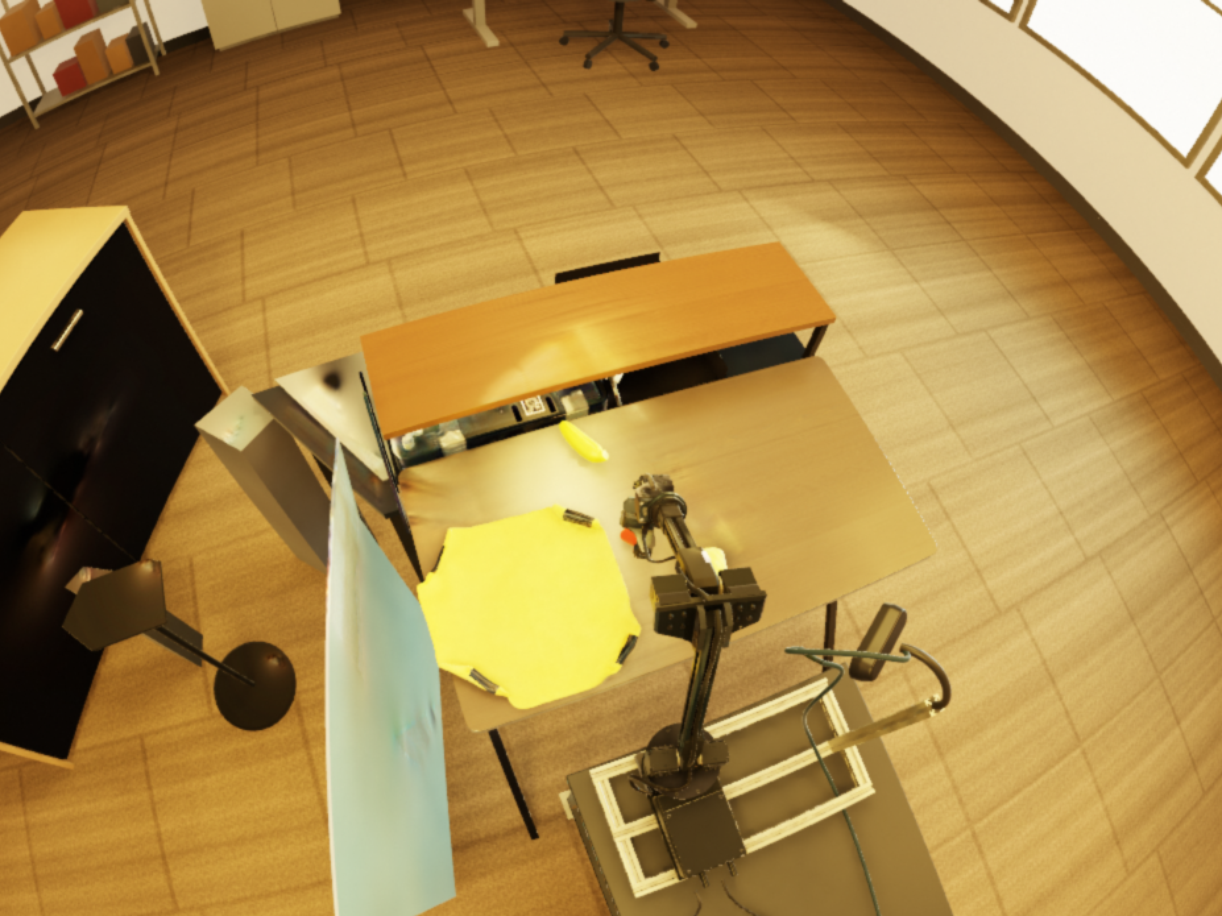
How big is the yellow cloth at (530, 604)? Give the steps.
Real span ≈ 29.9 cm
Edge pixels: (431, 637), (621, 576)
Span in the image = √((621 - 431)² + (637 - 576)²) = 200 px
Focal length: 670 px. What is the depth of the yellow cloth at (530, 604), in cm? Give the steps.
Distance = focal length · real span / span in the image = 670 · 29.9 / 200 = 100.2 cm
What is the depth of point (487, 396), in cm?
104.0
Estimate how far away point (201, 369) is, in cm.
187.6
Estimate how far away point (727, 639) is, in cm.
61.8
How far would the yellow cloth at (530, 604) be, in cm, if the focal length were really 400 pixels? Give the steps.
Distance = focal length · real span / span in the image = 400 · 29.9 / 200 = 59.8 cm
